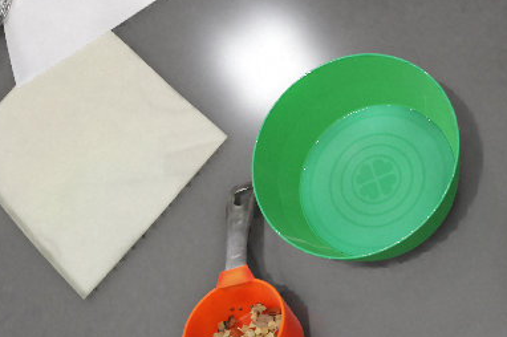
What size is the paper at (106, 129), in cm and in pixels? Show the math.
True span ≈ 13.7 cm
Edges: (18, 227), (157, 74)
Span in the image = √((157 − 18)² + (227 − 74)²) = 207 px
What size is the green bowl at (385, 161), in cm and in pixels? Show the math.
True span ≈ 11.7 cm
Edges: (252, 157), (460, 157)
Span in the image = 460 − 252 = 208 px
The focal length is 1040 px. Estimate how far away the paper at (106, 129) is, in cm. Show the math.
Distance = focal length × true span ÷ span in the image = 1040 × 13.7 ÷ 207 = 68.8 cm
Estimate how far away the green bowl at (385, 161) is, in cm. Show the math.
Distance = focal length × true span ÷ span in the image = 1040 × 11.7 ÷ 208 = 58.5 cm
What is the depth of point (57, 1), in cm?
75.1
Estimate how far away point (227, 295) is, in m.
0.591
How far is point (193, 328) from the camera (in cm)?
58.3
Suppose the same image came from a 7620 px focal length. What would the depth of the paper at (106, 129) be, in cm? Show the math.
Distance = focal length × true span ÷ span in the image = 7620 × 13.7 ÷ 207 = 504.3 cm
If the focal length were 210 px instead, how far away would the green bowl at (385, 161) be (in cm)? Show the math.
Distance = focal length × true span ÷ span in the image = 210 × 11.7 ÷ 208 = 11.8 cm
